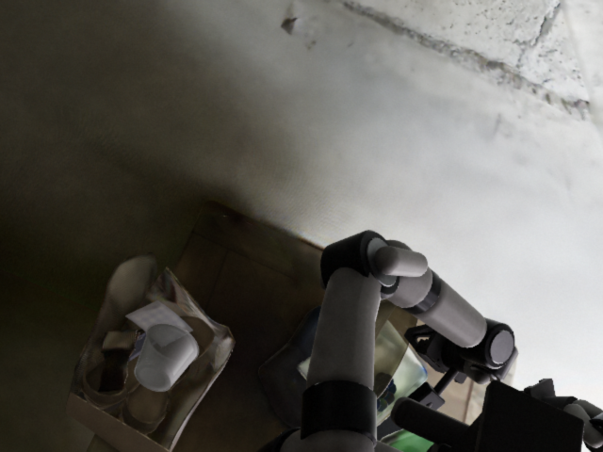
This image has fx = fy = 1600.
Along the viewing direction, how far away is the translucent white plastic cup at x=162, y=338? No need to be exact. Don't use digits.
=> two hundred forty centimetres
Distance of the point at x=129, y=426 from the lens? No need to be exact. Don't use digits.
=> two hundred thirty-eight centimetres
What's the depth of the point at x=405, y=277 in this frame? No need to be exact. Don't use digits.
=> two hundred three centimetres
I'd like to know which is nearer the camera: the point at x=397, y=253 or the point at x=109, y=354.
=> the point at x=397, y=253
How much distance separates the camera from the point at x=586, y=410? No need to be exact. Don't use digits.
=> two hundred thirty-eight centimetres
